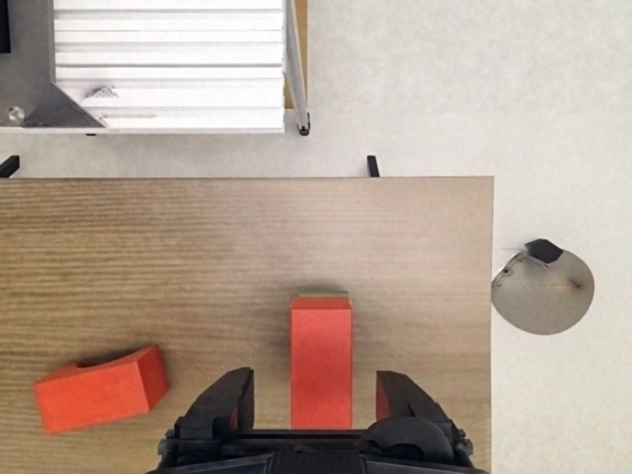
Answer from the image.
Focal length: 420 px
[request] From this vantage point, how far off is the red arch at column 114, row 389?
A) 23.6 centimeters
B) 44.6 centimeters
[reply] A) 23.6 centimeters
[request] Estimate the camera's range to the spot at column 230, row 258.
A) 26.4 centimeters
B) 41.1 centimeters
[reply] A) 26.4 centimeters
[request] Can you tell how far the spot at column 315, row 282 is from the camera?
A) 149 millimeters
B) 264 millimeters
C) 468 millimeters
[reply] B) 264 millimeters
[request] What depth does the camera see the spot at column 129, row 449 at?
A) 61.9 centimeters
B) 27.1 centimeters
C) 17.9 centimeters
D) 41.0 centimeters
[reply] B) 27.1 centimeters
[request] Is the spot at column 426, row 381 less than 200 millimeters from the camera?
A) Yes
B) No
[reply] B) No
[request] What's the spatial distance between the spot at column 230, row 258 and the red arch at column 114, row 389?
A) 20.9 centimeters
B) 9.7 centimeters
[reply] B) 9.7 centimeters
